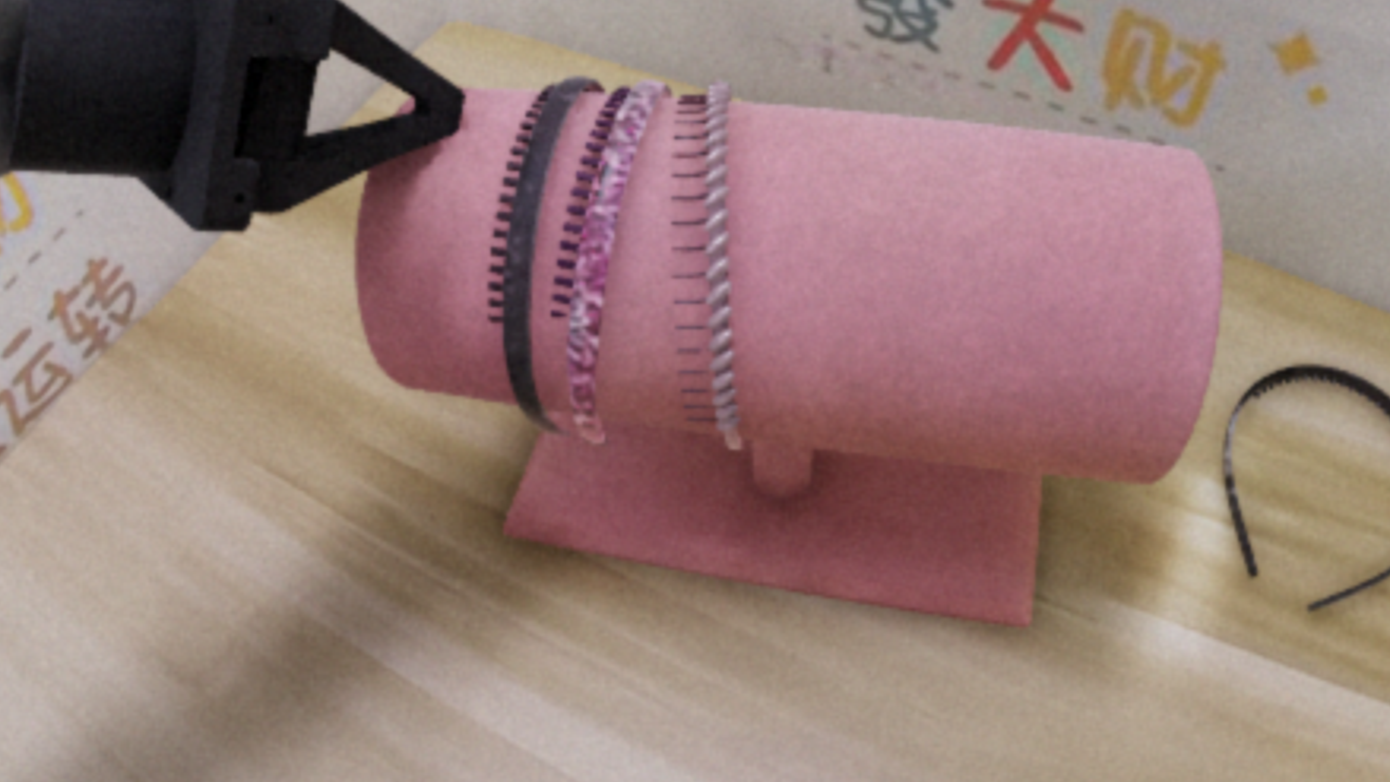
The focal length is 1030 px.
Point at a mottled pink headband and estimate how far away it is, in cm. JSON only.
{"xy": [600, 235], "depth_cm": 30.3}
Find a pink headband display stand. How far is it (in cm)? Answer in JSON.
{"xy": [900, 321], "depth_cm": 28.3}
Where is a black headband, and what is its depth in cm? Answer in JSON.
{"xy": [1369, 391], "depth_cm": 42.3}
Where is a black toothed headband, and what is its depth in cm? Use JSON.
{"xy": [524, 235], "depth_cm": 31.1}
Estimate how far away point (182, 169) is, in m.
0.255
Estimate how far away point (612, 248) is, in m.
0.307
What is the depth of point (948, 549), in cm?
41.6
